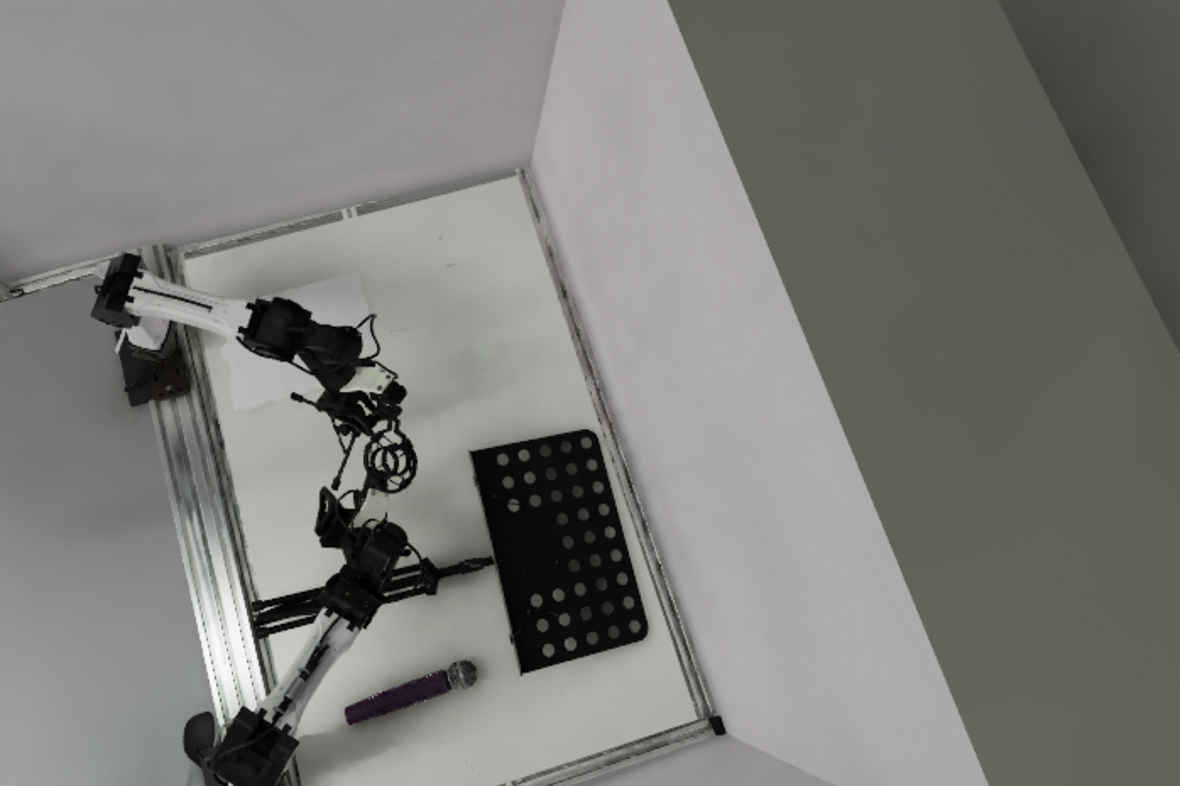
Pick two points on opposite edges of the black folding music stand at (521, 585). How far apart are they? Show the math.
True span: about 39.7 cm
Opposite edges: (484, 448), (543, 667)
Span in pixels = sqrt((543 - 484)^2 + (667 - 448)^2) = 227 px
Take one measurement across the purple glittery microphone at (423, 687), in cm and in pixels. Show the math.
True span: about 24.0 cm
Opposite edges: (345, 714), (476, 670)
Span in pixels = sqrt((476 - 345)^2 + (714 - 670)^2) = 138 px
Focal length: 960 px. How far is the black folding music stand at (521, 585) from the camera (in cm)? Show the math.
Distance = focal length * true span / span in pixels = 960 * 39.7 / 227 = 167.9 cm
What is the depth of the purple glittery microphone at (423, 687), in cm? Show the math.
Distance = focal length * true span / span in pixels = 960 * 24.0 / 138 = 167.0 cm
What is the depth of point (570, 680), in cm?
173.1
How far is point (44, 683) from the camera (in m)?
1.70
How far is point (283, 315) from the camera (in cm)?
143.7
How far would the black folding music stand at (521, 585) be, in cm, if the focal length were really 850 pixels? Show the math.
Distance = focal length * true span / span in pixels = 850 * 39.7 / 227 = 148.7 cm
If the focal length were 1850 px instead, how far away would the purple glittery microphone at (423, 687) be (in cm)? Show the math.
Distance = focal length * true span / span in pixels = 1850 * 24.0 / 138 = 321.7 cm
